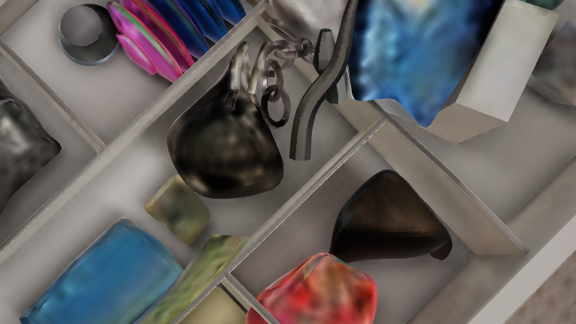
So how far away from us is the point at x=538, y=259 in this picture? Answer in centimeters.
34.5

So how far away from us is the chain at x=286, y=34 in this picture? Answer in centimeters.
36.7

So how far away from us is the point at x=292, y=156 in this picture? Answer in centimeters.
34.4

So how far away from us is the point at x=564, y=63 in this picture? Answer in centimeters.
38.4

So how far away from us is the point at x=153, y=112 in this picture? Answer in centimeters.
36.3

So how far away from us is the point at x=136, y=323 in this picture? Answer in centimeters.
36.0

